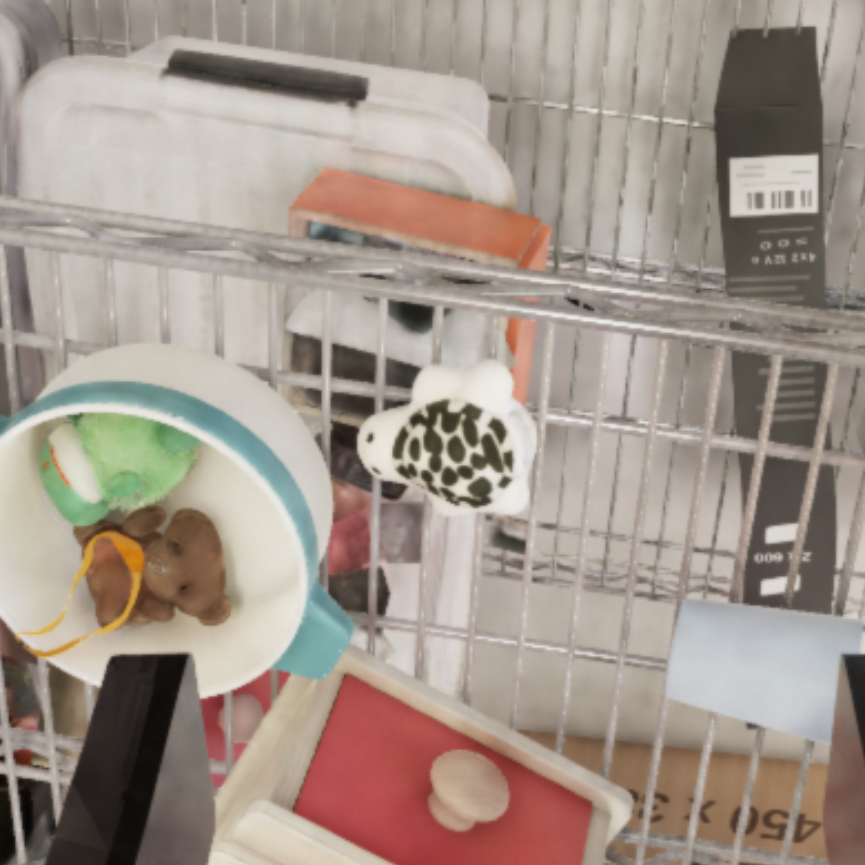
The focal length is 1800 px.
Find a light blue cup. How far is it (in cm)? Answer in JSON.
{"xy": [795, 659], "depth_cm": 65.3}
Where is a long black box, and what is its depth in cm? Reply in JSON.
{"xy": [775, 242], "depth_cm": 109.9}
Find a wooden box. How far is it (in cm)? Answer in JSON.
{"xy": [446, 806], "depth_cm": 67.6}
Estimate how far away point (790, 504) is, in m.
1.197
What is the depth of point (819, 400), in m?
1.155
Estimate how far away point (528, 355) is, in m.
1.077
